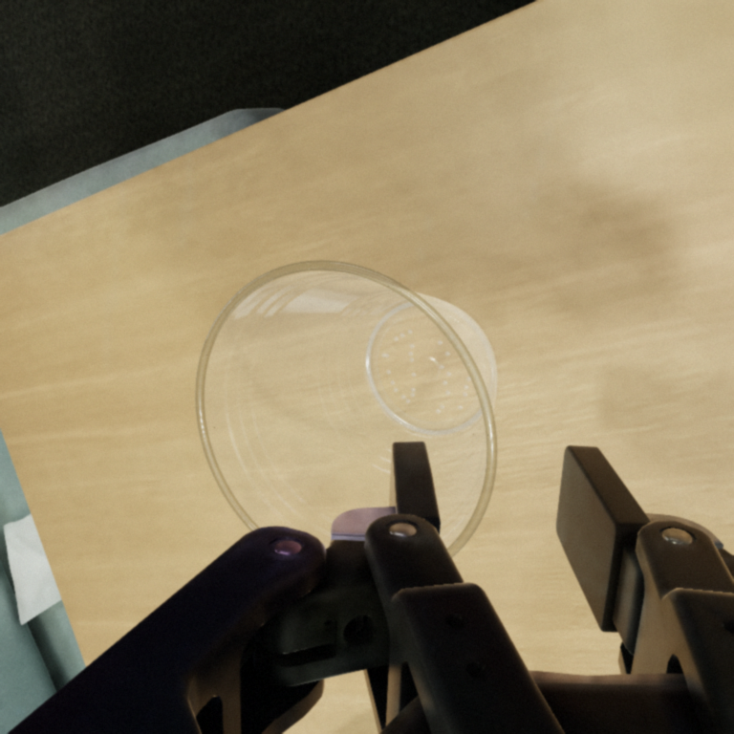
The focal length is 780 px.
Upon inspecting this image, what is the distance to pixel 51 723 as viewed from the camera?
0.083 meters

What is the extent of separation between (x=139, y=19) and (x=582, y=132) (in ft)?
3.633

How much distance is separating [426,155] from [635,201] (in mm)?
71

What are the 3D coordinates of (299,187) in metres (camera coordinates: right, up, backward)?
(-0.025, 0.067, -0.291)

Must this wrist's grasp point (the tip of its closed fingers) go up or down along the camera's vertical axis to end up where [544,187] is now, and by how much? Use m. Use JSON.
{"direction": "up", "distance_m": 0.083}

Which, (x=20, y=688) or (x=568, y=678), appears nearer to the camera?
(x=568, y=678)

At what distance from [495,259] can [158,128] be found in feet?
3.507

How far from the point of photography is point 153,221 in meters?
0.326

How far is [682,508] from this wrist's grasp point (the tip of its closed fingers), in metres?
0.115

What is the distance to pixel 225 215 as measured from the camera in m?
0.309

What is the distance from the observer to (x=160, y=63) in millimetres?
1174

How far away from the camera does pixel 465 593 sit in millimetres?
101

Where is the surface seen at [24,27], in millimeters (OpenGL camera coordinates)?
(-558, 553, -1266)

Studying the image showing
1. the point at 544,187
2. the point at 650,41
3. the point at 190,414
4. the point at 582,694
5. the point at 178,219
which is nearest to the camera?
the point at 582,694

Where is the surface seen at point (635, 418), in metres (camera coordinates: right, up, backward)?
(0.088, -0.017, -0.256)

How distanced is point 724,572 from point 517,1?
3.115ft

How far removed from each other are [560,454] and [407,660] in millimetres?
185

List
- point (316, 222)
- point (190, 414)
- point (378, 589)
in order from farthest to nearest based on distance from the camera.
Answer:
point (190, 414)
point (316, 222)
point (378, 589)

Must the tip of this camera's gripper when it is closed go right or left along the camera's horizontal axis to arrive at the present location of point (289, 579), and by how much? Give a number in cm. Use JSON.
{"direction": "left", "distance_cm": 3.8}

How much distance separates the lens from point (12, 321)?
38.0cm

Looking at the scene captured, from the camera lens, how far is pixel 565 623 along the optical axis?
28.5cm

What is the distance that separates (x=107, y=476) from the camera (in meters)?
0.377

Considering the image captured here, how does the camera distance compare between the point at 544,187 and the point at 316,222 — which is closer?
the point at 544,187

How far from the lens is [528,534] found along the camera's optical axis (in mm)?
283

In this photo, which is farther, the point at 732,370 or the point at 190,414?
the point at 190,414

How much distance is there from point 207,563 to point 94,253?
0.491ft

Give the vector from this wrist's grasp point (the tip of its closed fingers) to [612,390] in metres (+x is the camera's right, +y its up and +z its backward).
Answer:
(0.054, 0.018, -0.085)
